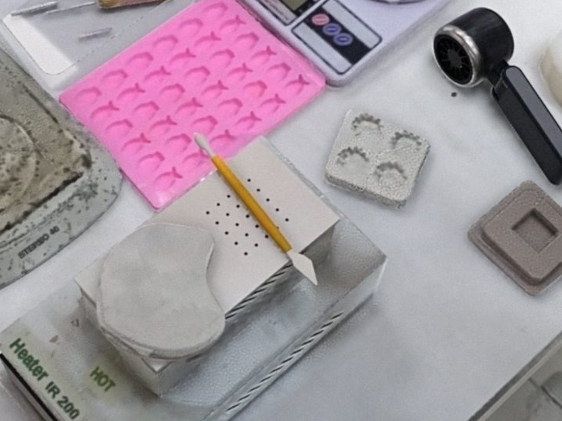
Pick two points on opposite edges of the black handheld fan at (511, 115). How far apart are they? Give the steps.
Real size ≈ 16.5 cm
Edge pixels: (457, 17), (547, 180)
Size in pixels = √((547 - 457)² + (180 - 17)²) = 186 px
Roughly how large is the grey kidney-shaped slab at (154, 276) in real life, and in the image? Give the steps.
Real size ≈ 9.6 cm
Edge pixels: (148, 224), (166, 361)
Size in pixels = √((166 - 148)² + (361 - 224)²) = 138 px
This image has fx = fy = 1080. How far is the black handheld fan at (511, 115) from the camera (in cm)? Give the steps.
Depth = focal length × real size / size in pixels = 1080 × 16.5 / 186 = 95.8 cm
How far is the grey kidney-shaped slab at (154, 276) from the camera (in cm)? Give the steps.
Depth = focal length × real size / size in pixels = 1080 × 9.6 / 138 = 75.1 cm
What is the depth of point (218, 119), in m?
0.942
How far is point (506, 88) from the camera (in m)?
0.954
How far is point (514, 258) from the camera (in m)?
0.897
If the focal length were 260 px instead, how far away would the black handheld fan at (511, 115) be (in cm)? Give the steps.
Depth = focal length × real size / size in pixels = 260 × 16.5 / 186 = 23.1 cm
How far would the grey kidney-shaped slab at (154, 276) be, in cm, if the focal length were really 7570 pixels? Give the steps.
Depth = focal length × real size / size in pixels = 7570 × 9.6 / 138 = 526.6 cm
